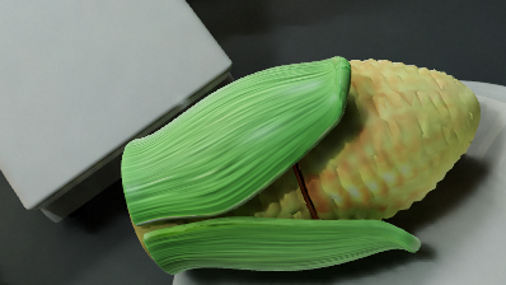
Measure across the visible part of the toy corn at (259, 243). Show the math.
Real size ≈ 5.7 cm
Opposite edges: (146, 247), (417, 238)
Apparent size = sqrt((417 - 146)^2 + (247 - 238)^2) = 271 px
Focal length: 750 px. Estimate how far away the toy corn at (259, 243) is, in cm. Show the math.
Depth = focal length * real size / apparent size = 750 * 5.7 / 271 = 15.8 cm
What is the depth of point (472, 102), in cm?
15.8
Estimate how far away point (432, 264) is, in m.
0.157
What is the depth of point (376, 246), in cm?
15.3
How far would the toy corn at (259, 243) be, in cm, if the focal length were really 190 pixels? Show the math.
Depth = focal length * real size / apparent size = 190 * 5.7 / 271 = 4.0 cm
